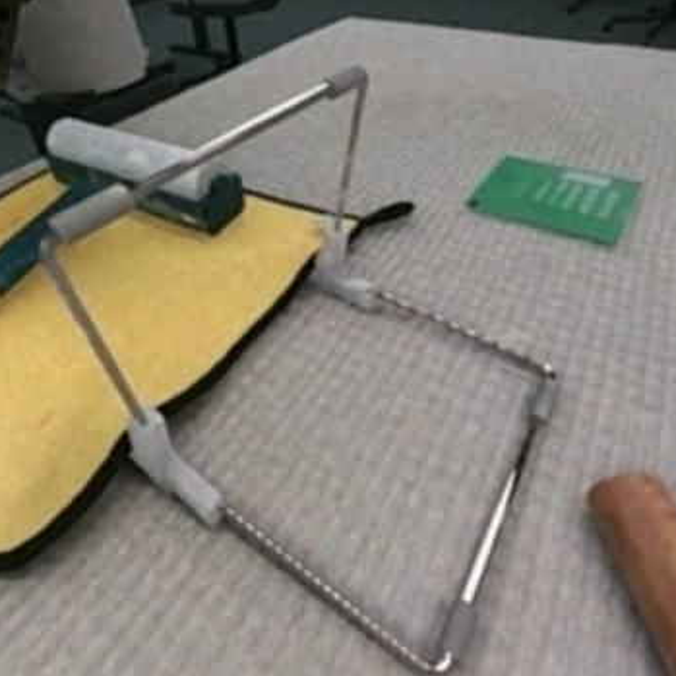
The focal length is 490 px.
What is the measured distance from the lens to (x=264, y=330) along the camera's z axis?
27.0cm

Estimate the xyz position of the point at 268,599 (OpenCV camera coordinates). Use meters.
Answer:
(-0.027, 0.089, 0.192)

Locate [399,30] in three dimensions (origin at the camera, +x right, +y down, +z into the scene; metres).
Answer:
(0.089, -0.462, 0.666)

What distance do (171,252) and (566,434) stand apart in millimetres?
246

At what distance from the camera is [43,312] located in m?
0.279

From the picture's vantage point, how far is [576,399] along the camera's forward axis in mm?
246

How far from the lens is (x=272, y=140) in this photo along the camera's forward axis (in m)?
0.434

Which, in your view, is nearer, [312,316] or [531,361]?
[531,361]

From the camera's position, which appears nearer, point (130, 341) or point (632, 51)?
point (130, 341)

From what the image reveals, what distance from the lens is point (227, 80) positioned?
545 mm

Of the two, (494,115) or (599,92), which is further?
(599,92)

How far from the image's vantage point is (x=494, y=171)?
1.250 feet

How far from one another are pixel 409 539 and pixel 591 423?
0.100 m

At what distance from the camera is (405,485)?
0.719 ft

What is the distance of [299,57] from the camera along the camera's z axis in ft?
1.956

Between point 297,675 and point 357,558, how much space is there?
0.040 metres

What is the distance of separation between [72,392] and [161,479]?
77 mm

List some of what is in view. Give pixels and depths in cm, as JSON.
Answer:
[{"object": "green flat packet", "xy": [609, 208], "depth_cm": 34.3}, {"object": "metal folding stand", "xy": [190, 485], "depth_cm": 20.3}]
